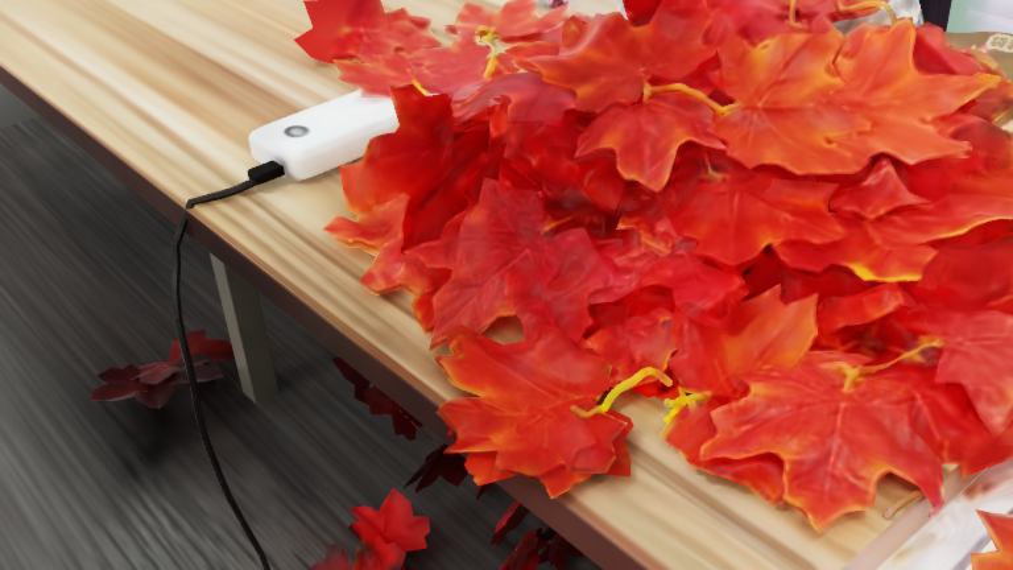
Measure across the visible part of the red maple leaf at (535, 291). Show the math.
Actual size ≈ 9.1 cm
Edge pixels: (456, 259), (589, 313)
Size in the image = sqrt((589 - 456)^2 + (313 - 259)^2) = 144 px
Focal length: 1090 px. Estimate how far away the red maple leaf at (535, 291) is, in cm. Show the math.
Depth = focal length * actual size / size in the image = 1090 * 9.1 / 144 = 68.9 cm
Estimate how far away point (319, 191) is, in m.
0.82
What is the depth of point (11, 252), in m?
2.23
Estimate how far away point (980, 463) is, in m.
0.55
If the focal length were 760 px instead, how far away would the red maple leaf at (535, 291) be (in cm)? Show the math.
Depth = focal length * actual size / size in the image = 760 * 9.1 / 144 = 48.0 cm
